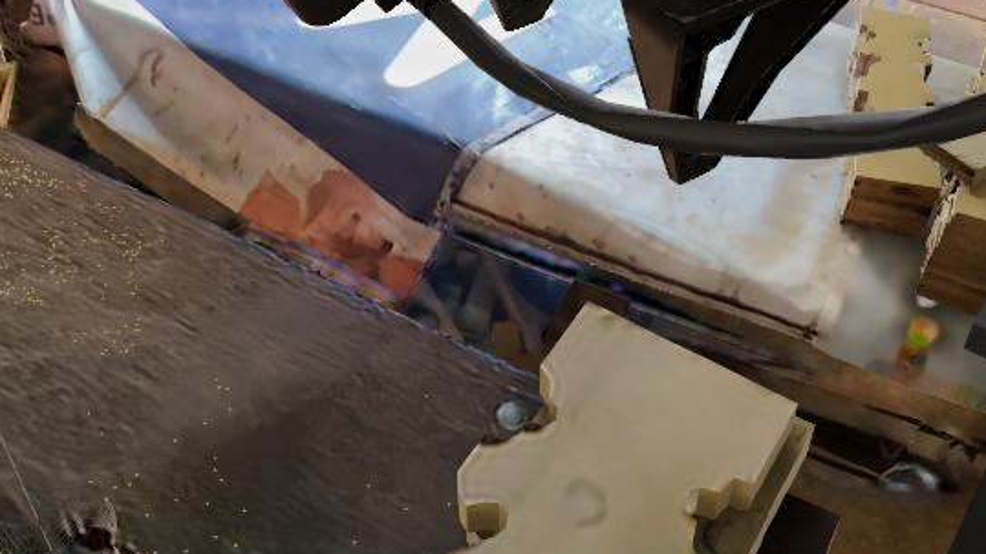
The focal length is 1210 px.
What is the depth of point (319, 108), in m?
1.094
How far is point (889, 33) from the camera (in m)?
1.076
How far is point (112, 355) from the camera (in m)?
0.354
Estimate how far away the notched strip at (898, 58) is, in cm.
103.3
